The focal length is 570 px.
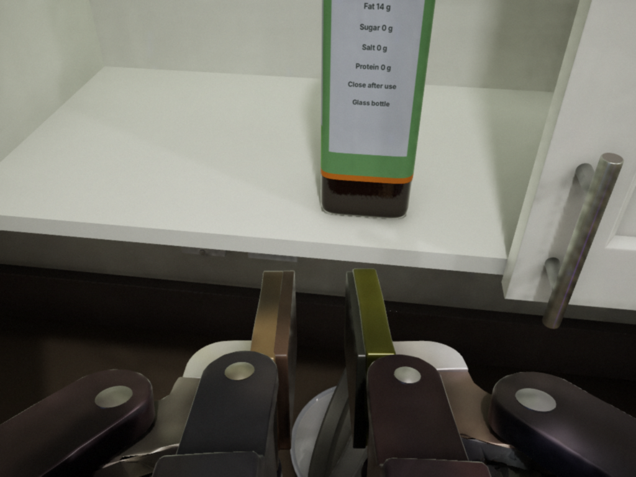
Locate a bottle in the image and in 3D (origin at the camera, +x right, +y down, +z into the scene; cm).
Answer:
[356,165], at (2.9, -5.5, 43.2)

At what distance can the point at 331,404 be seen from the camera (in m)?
0.84

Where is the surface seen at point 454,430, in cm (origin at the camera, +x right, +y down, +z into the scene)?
(1.9, 2.7, 8.0)

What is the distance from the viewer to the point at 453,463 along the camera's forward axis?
66mm

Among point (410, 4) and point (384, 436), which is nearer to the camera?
point (384, 436)

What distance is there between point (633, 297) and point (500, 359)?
1.782 ft

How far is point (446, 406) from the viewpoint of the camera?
0.276ft

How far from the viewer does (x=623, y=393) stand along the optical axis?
89.2 cm

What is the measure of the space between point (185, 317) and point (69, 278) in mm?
199

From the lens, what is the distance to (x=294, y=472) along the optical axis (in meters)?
0.79

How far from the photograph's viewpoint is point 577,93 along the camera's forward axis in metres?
0.32

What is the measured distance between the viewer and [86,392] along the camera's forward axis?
86 mm

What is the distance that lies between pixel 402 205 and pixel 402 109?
8.3cm

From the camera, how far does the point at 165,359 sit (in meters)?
0.94

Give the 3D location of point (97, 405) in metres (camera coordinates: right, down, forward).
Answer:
(-0.032, 0.024, 0.083)

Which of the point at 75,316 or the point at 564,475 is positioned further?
the point at 75,316

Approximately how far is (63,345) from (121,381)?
0.97 meters

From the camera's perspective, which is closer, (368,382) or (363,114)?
(368,382)
